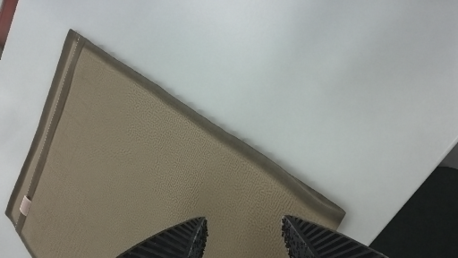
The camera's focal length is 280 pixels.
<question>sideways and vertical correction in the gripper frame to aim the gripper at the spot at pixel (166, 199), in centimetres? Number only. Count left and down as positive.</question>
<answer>+7.3, +5.7</answer>
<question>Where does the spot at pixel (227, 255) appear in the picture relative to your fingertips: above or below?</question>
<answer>Below</answer>
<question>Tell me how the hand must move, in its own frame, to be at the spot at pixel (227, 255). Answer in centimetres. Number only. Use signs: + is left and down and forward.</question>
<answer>+0.9, +8.9, +8.4</answer>
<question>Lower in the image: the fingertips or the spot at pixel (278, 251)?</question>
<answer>The spot at pixel (278, 251)</answer>
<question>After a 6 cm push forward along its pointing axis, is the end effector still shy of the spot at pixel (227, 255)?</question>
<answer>Yes</answer>
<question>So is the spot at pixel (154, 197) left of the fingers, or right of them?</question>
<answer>left</answer>
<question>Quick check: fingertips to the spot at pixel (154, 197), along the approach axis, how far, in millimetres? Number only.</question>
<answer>138</answer>
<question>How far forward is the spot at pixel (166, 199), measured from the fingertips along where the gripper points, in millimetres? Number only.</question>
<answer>129</answer>
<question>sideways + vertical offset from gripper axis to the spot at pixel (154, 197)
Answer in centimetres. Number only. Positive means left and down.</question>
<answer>+8.8, +6.0</answer>
